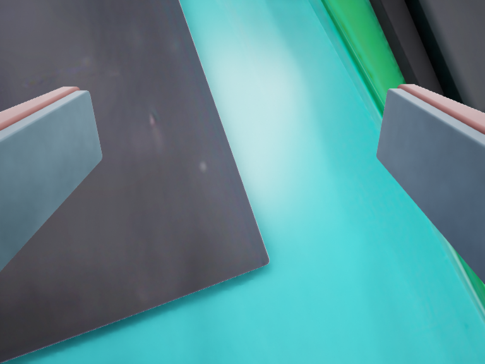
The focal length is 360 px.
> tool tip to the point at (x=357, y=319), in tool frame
5.8 cm to the right, 11.1 cm down, 2.1 cm forward
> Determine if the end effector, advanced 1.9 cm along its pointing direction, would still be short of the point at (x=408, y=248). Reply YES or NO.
YES
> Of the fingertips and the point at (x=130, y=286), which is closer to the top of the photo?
the fingertips
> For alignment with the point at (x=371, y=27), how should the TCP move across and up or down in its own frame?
6.8 cm to the right, 1.8 cm up
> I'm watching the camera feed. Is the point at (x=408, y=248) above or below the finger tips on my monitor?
below
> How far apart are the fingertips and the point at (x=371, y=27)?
12.0 cm
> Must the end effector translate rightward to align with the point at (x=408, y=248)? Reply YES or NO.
YES
